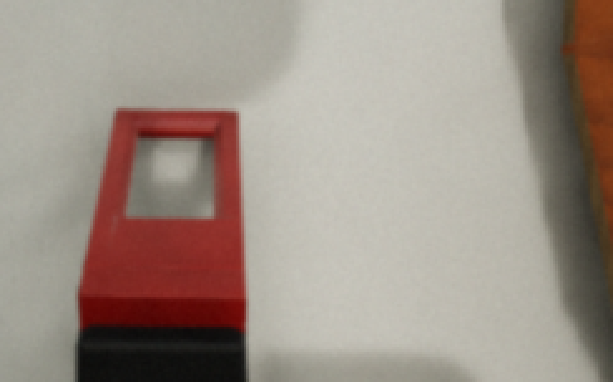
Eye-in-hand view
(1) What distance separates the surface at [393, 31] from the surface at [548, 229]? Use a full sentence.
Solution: The surface at [393, 31] and the surface at [548, 229] sit about 3.4 cm from each other.
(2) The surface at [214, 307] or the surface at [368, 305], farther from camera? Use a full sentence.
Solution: Out of the surface at [214, 307] and the surface at [368, 305], the one further from the camera is the surface at [368, 305].
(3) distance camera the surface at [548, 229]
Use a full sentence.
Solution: From the lens, the surface at [548, 229] is about 14.2 cm away.
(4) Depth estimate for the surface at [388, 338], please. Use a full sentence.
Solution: The surface at [388, 338] appears at a camera distance of 14.1 cm.
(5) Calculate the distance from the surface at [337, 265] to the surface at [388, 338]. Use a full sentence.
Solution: The 3D distance between the surface at [337, 265] and the surface at [388, 338] comes to 1.2 cm.
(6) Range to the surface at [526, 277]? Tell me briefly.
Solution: The scene depth at the surface at [526, 277] is 14.3 cm.
